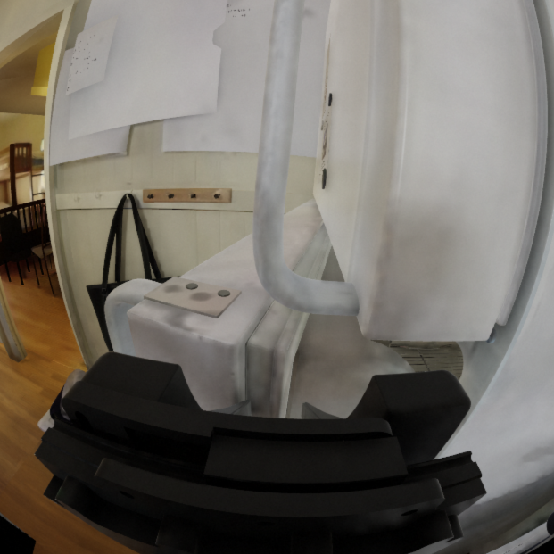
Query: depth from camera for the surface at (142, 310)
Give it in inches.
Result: Roughly 5.5 inches.
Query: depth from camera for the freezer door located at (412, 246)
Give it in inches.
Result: Roughly 3.6 inches.
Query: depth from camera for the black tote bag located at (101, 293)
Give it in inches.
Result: Roughly 36.2 inches.
